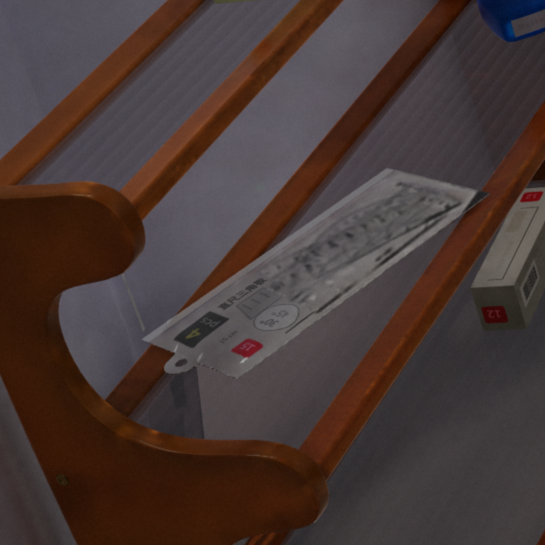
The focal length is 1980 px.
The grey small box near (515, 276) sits 115 cm from the camera.
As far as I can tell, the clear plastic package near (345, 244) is 101 cm from the camera.
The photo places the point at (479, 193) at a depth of 101 cm.
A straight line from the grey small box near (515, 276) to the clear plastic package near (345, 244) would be 18 cm long.
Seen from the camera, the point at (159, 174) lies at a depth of 83 cm.
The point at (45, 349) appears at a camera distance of 87 cm.
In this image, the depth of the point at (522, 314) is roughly 115 cm.
